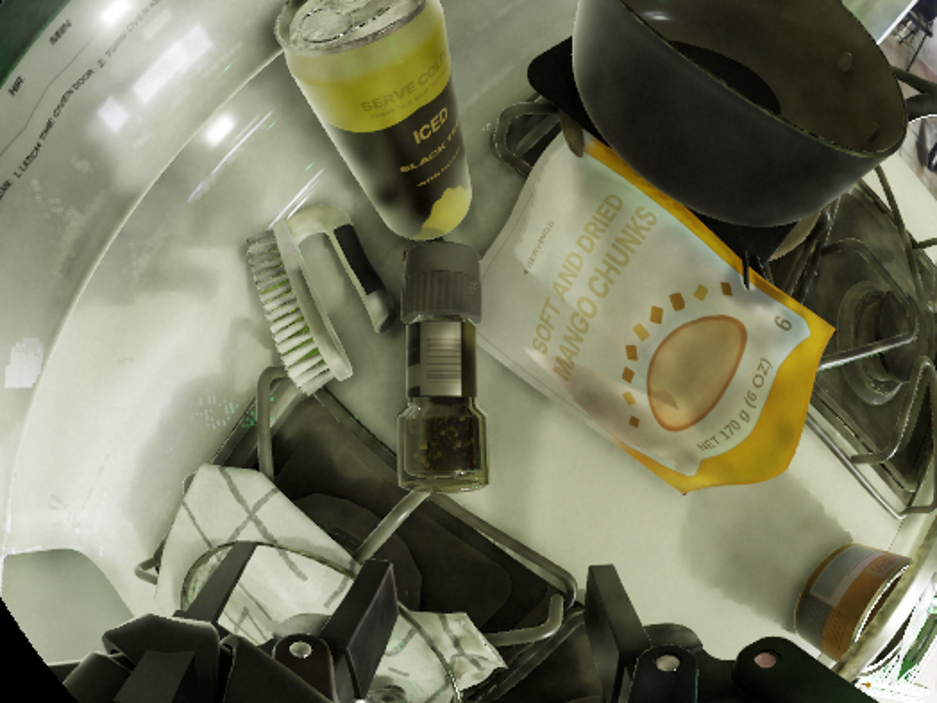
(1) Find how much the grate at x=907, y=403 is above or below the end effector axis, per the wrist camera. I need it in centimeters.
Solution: 1.7 centimeters up.
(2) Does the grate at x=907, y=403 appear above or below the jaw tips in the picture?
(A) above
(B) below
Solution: A
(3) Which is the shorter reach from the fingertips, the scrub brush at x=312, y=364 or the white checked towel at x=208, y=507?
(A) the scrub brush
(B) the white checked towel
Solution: A
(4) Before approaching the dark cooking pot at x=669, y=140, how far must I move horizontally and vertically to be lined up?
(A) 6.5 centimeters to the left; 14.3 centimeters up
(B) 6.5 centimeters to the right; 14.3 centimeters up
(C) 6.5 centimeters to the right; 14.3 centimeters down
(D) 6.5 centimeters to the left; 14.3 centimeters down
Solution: B
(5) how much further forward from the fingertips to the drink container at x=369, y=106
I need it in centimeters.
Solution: 1.1 centimeters.
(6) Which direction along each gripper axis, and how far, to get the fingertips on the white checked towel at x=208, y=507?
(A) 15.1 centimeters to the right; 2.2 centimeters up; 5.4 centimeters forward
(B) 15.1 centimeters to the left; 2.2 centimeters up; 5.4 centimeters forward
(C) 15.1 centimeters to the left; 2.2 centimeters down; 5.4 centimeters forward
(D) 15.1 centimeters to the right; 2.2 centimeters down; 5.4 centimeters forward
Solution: C
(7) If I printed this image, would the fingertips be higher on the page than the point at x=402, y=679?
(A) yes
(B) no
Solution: A
